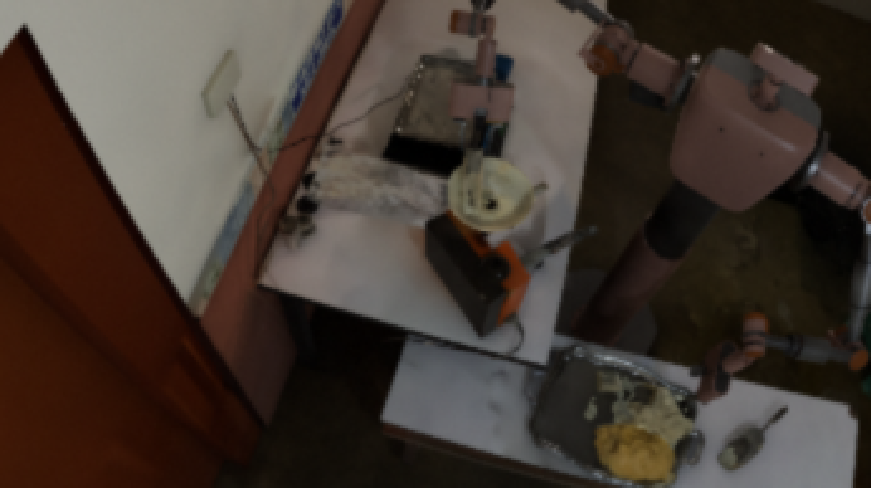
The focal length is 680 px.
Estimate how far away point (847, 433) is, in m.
1.645
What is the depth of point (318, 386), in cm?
250.6
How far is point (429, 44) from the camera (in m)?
2.257
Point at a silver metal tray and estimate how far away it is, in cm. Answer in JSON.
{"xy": [562, 403], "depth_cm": 176.6}
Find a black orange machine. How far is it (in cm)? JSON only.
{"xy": [459, 247], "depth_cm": 157.6}
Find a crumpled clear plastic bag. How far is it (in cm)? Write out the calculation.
Location: (353, 192)
Endpoints: (317, 173), (440, 207)
Span in the image = sqrt((440 - 317)^2 + (207 - 173)^2) = 128 px
Physical span ≈ 36.4 cm
Distance = focal length * physical span / span in the image = 680 * 36.4 / 128 = 193.4 cm
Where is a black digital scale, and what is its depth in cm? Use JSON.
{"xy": [451, 157], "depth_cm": 190.3}
